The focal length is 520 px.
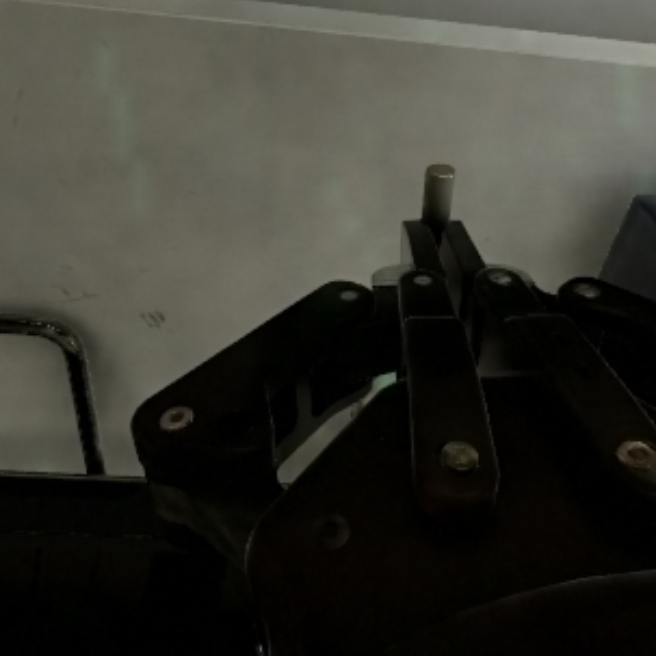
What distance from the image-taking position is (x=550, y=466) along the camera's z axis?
0.265ft

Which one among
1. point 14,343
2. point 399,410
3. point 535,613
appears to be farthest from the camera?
point 14,343

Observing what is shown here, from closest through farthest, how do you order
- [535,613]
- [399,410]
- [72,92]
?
[535,613]
[399,410]
[72,92]

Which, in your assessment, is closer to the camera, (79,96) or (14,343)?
(79,96)

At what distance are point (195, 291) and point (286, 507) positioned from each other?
20.4 centimetres

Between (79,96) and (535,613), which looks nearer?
(535,613)

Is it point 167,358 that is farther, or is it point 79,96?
point 167,358

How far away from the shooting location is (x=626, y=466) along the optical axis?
0.239 ft

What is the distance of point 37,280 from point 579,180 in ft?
0.85

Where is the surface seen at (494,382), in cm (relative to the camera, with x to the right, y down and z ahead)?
(3.1, 0.9, 9.6)

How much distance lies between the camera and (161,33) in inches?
6.89

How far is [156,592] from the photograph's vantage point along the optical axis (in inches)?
11.62

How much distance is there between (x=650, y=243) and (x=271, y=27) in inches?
6.24

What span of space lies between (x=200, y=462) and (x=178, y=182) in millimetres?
165

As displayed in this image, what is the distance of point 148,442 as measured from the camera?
86mm

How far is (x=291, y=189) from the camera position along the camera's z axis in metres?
0.22

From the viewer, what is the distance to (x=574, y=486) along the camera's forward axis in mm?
78

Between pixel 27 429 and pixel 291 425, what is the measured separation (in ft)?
1.03

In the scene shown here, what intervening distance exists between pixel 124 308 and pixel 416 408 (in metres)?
0.23

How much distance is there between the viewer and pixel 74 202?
229 millimetres

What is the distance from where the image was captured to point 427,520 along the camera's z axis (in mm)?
74

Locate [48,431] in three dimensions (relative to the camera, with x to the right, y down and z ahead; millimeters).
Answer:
(-181, 64, 363)

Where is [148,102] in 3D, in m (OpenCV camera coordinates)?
(-0.069, -0.088, 0.194)
